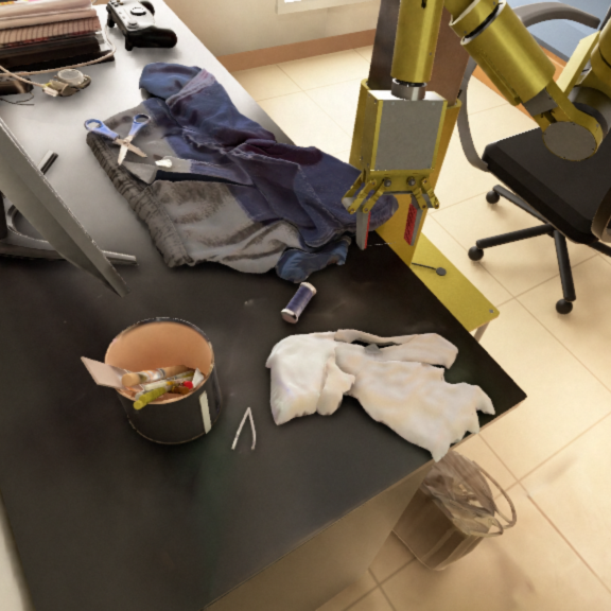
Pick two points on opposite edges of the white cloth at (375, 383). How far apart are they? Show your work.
Actual span ≈ 27.5 cm
Endpoints: (267, 358), (495, 411)
Span in pixels = √((495 - 267)² + (411 - 358)²) = 234 px
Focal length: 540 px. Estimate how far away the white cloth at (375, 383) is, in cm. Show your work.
Distance = focal length × actual span / span in pixels = 540 × 27.5 / 234 = 63.5 cm
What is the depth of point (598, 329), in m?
1.767
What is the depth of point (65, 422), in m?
0.565
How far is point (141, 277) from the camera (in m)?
0.700
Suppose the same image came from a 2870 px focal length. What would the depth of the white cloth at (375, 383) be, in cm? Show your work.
Distance = focal length × actual span / span in pixels = 2870 × 27.5 / 234 = 337.3 cm
